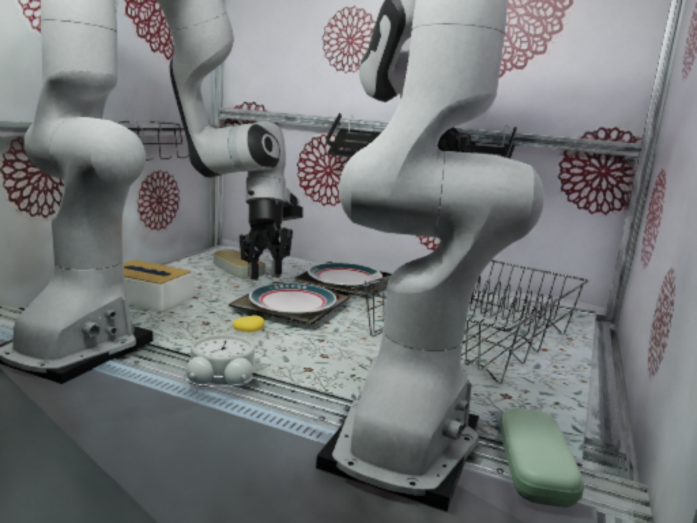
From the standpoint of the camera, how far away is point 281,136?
4.060ft

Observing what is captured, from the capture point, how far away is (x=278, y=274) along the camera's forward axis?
1.189 metres

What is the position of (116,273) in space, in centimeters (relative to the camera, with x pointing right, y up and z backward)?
(-40.7, -2.0, -96.9)

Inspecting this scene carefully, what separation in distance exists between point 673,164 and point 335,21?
3.084ft

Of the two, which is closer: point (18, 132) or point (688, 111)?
point (688, 111)

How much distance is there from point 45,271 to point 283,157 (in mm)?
610

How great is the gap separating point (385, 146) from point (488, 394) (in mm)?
488

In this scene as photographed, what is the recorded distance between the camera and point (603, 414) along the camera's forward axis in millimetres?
900

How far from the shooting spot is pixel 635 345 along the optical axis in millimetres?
1089

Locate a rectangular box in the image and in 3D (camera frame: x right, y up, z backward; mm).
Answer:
[165,301], at (-394, -86, -1190)

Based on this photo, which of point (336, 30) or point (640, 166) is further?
point (336, 30)

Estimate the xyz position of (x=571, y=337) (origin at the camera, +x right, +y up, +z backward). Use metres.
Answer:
(0.488, -0.166, -1.213)

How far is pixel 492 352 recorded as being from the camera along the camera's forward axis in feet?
3.621

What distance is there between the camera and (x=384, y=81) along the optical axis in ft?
3.440

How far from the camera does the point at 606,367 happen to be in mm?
1093

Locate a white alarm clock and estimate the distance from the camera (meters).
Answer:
(229,367), 0.871 meters

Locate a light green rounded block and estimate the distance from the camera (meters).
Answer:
[549, 465], 0.670 meters

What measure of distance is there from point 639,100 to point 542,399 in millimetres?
787

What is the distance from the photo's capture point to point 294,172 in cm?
167.8
